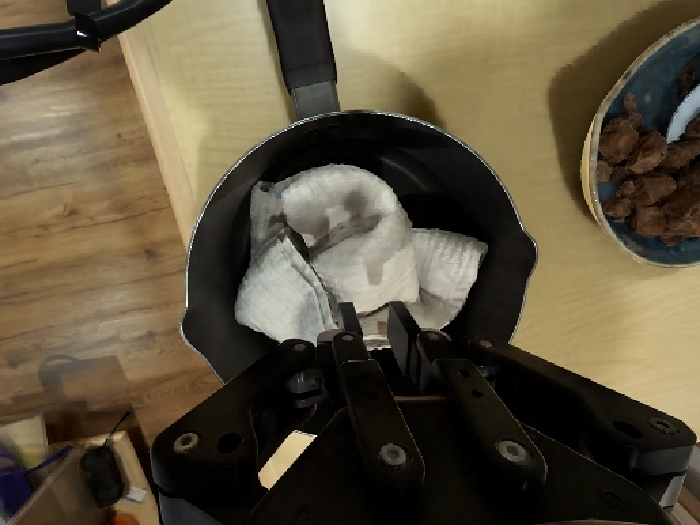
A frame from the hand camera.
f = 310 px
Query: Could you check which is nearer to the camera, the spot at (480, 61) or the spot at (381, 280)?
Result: The spot at (381, 280).
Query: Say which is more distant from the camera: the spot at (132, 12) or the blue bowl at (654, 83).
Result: The blue bowl at (654, 83).
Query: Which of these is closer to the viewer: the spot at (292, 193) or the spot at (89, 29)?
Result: The spot at (89, 29).
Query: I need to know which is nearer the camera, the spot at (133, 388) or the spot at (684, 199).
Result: The spot at (684, 199).
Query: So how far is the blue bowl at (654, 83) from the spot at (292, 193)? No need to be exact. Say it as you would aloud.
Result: Thirty centimetres.
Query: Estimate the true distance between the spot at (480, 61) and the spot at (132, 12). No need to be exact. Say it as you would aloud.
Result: Twenty-five centimetres.
